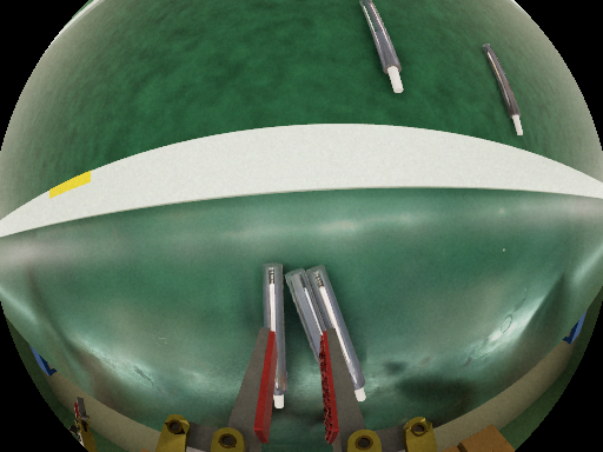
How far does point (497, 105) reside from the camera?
5.54 inches

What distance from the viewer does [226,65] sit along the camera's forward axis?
5.53 inches

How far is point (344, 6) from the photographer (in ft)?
0.448

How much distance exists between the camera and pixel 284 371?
0.444 feet

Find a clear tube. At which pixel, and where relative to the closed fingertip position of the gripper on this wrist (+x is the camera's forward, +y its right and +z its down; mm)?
(309, 307), offset (28, 7, -13)

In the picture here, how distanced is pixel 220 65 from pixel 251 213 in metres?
0.137

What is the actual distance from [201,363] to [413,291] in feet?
0.621

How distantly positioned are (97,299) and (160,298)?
10.5 centimetres

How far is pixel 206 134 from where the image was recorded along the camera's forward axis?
0.144 m

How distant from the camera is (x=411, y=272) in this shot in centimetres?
14.4

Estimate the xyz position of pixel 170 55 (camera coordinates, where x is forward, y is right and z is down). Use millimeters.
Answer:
(139, -134, -173)

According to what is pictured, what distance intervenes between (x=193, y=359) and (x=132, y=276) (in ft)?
0.303

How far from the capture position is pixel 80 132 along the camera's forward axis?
142mm

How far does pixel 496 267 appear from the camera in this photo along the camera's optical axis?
0.475 feet

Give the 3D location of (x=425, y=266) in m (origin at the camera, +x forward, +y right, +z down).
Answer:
(0.144, 0.096, 0.031)
